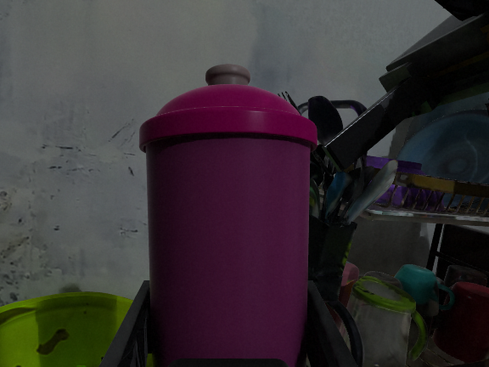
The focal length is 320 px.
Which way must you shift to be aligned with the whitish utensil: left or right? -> right
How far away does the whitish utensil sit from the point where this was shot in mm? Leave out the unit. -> 324
